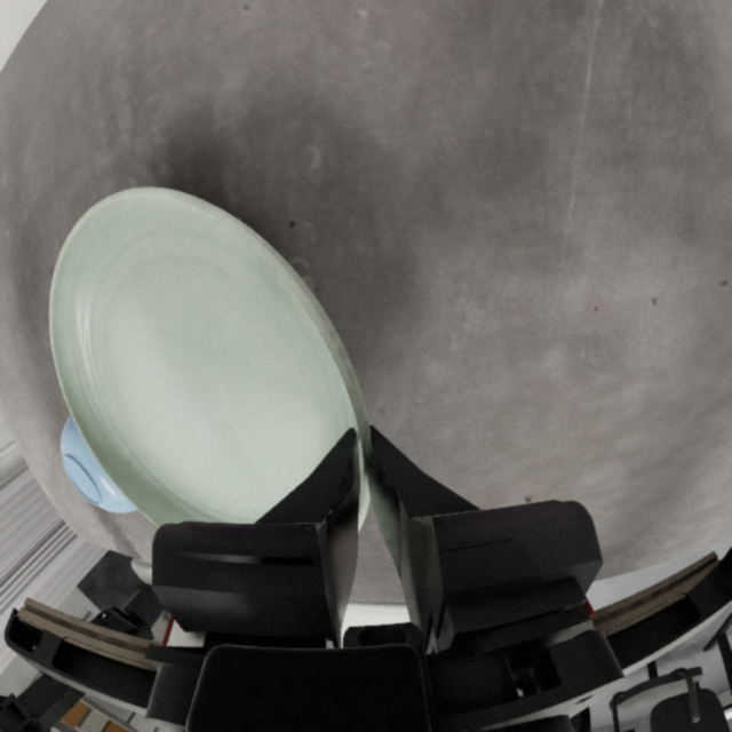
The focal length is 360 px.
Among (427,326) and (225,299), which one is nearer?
(225,299)

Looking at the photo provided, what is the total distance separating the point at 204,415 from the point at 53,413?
0.388 m

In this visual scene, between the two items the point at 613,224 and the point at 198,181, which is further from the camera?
the point at 198,181

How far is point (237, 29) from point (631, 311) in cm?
28.1

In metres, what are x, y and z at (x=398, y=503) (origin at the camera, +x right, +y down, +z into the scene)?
(0.008, 0.032, 0.080)

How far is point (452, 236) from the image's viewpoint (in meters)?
0.167

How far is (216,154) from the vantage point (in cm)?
17.6

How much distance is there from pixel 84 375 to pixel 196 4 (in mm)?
260

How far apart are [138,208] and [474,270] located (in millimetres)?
157

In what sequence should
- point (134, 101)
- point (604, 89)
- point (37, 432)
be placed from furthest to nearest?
point (37, 432)
point (134, 101)
point (604, 89)

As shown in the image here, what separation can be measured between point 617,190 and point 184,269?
0.206 metres

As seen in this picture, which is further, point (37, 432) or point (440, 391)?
point (37, 432)

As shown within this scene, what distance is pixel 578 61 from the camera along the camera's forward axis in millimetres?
111

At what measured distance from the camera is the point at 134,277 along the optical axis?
0.144m

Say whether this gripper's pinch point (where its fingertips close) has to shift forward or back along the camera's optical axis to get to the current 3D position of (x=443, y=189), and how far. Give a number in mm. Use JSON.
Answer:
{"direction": "forward", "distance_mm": 32}

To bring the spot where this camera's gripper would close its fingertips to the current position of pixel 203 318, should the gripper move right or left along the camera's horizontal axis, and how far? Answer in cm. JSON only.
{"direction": "left", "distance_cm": 6.8}

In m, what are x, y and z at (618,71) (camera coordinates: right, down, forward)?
(0.128, -0.150, 0.106)

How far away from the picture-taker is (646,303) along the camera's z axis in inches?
5.90

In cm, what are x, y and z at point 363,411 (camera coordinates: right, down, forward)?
(-0.1, 1.4, 10.7)

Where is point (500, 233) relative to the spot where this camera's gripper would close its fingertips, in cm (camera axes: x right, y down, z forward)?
(6.7, -9.2, 3.4)

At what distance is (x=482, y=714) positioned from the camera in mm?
22

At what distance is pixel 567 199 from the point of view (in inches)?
5.65

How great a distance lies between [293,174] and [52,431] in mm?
500

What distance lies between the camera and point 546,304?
0.548 feet

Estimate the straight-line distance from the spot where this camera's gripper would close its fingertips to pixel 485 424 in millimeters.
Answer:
104

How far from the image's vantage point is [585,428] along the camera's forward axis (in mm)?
186

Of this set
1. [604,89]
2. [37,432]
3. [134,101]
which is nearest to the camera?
[604,89]
